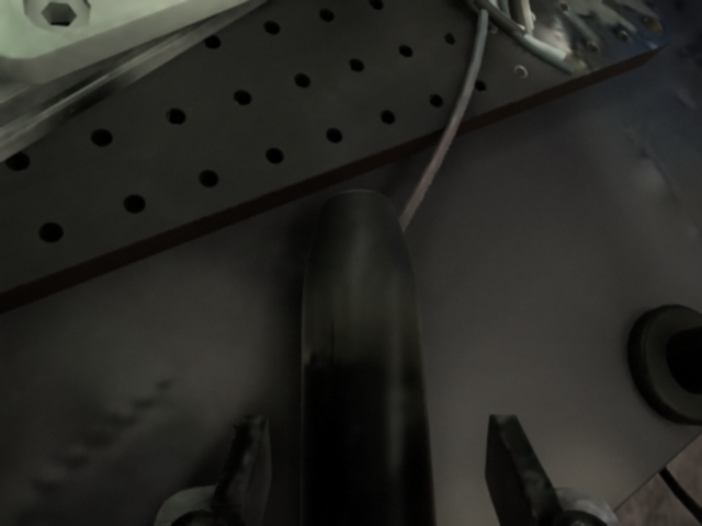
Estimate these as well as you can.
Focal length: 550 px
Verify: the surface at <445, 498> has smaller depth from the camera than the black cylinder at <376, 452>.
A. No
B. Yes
A
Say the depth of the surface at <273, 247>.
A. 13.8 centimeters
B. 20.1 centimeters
B
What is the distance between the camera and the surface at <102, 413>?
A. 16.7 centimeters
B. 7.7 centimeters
A
